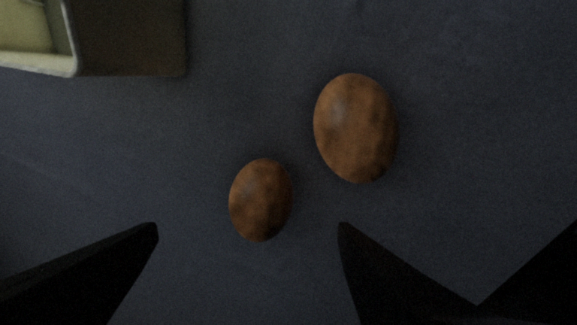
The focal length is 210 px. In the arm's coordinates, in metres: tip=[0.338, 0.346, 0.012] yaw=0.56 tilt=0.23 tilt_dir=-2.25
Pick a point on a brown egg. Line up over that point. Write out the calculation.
Brown egg: at (349, 133)
Spot straight below the gripper: (264, 204)
Offset right in the image ≈ 0.043 m
Offset up in the image ≈ 0.045 m
Image right, in the arm's axes = (cos(yaw), sin(yaw)) = (cos(0.56), sin(0.56)) = (0.847, 0.531)
Image up, in the arm's axes = (-sin(yaw), cos(yaw)) = (-0.531, 0.847)
Move = offset right × image right + offset up × image up = 0.043 × (0.847, 0.531) + 0.045 × (-0.531, 0.847) = (0.013, 0.061) m
New position = tip + move = (0.338, 0.346) + (0.013, 0.061) = (0.351, 0.407) m
Length of the move = √(0.013² + 0.061²) = 0.062 m
Lined up already (within 0.02 m)? 0.062 ≥ 0.02, so no
